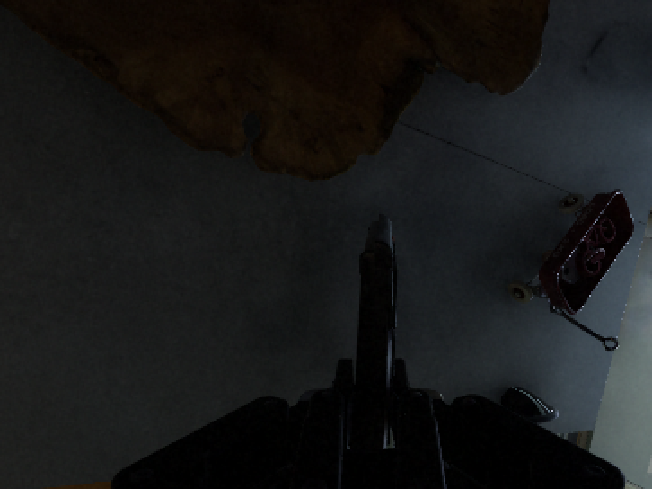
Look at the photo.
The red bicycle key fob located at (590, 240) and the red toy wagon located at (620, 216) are 43 mm apart.
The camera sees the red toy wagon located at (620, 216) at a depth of 363 mm.
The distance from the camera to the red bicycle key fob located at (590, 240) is 347 mm.
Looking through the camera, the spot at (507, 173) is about 347 mm away.
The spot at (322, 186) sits 278 mm from the camera.
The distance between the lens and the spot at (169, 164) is 240 mm.
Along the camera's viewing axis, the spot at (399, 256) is 307 mm out.
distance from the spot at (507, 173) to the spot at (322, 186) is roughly 156 mm
